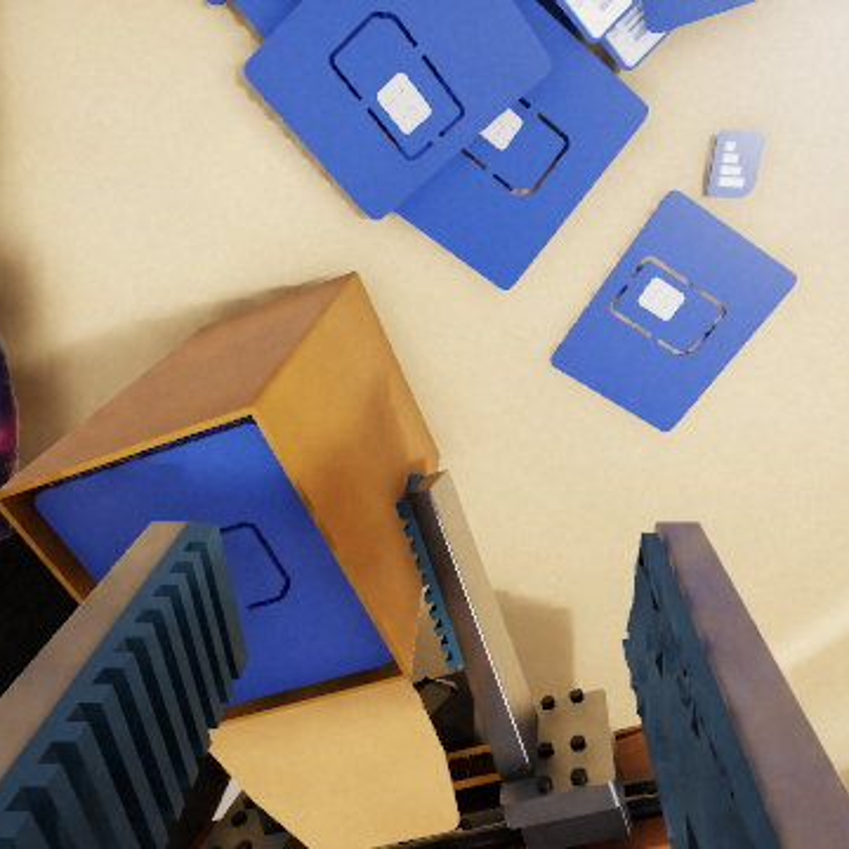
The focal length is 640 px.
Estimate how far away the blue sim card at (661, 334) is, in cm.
16.8
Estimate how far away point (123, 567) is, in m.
0.076
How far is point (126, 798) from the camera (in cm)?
6.4
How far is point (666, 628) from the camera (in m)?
0.070
